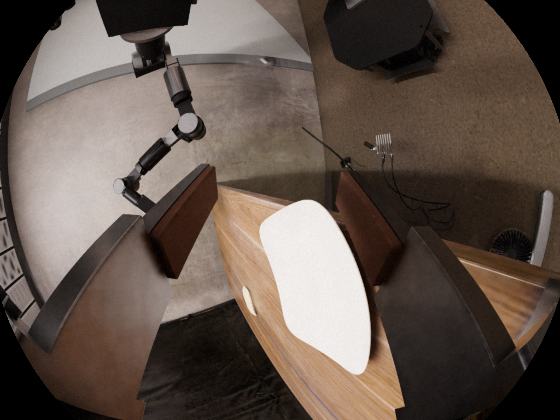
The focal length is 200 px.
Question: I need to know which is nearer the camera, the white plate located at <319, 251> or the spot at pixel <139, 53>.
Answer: Checking the white plate located at <319, 251> against the spot at pixel <139, 53>, the one with less depth is the white plate located at <319, 251>.

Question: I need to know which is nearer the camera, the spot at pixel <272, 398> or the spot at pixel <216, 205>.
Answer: Checking the spot at pixel <272, 398> against the spot at pixel <216, 205>, the one with less depth is the spot at pixel <272, 398>.

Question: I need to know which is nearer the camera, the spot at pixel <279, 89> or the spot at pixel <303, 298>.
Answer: Checking the spot at pixel <279, 89> against the spot at pixel <303, 298>, the one with less depth is the spot at pixel <303, 298>.

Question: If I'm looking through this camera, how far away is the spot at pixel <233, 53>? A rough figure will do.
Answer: In this image, the depth of the spot at pixel <233, 53> is roughly 103 cm.

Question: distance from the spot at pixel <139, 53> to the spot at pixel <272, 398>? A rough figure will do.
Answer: Between the spot at pixel <139, 53> and the spot at pixel <272, 398>, the distance is 137 cm.

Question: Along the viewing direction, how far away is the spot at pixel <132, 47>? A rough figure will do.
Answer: Along the camera's viewing axis, the spot at pixel <132, 47> is 72 cm out.

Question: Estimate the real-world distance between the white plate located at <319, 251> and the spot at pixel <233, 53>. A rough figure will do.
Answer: A string stretched from the white plate located at <319, 251> to the spot at pixel <233, 53> would measure 139 cm.

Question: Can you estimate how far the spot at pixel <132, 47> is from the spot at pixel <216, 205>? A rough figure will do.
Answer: From the spot at pixel <216, 205> to the spot at pixel <132, 47> it is 118 cm.

